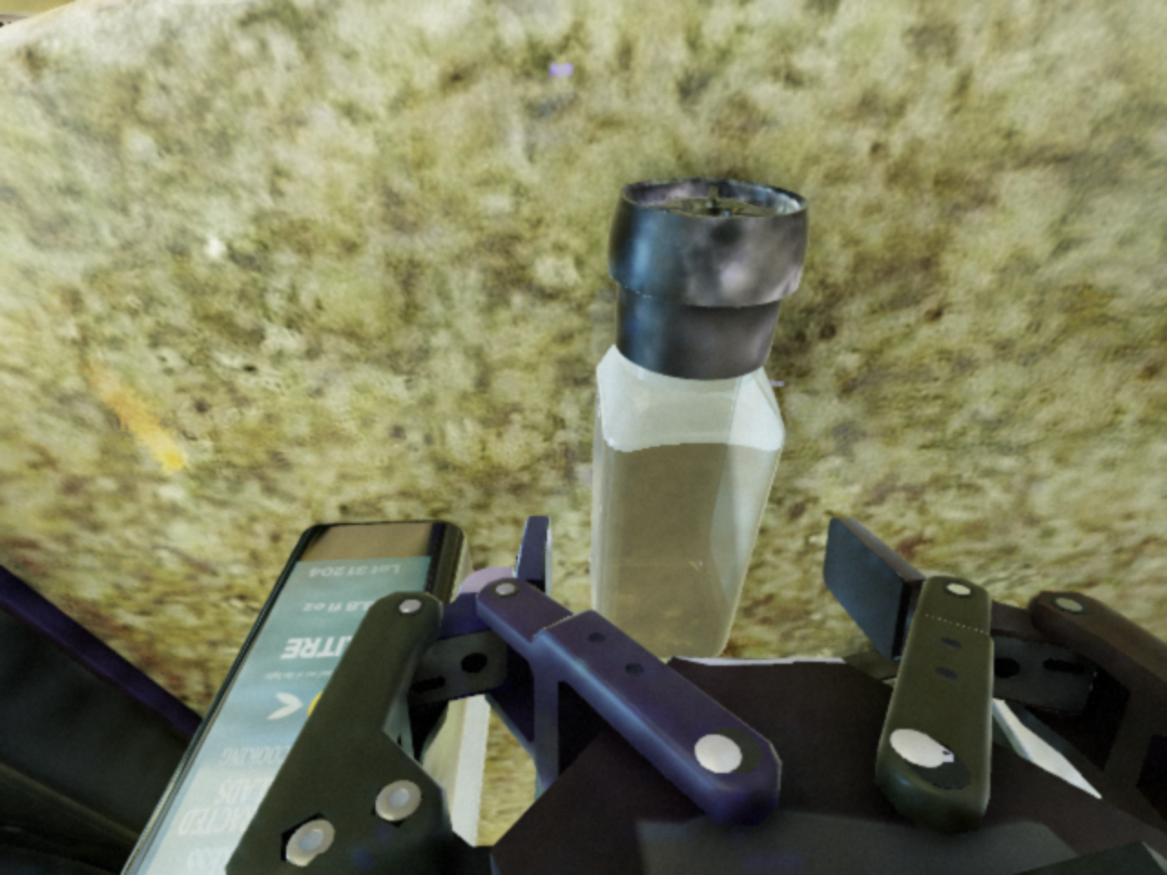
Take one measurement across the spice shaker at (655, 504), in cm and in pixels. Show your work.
Real size ≈ 5.7 cm
Edge pixels: (592, 495), (761, 520)
Size in pixels = √((761 - 592)² + (520 - 495)²) = 171 px
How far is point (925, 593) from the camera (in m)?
0.112
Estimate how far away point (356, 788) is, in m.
0.067
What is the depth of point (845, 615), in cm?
29.4
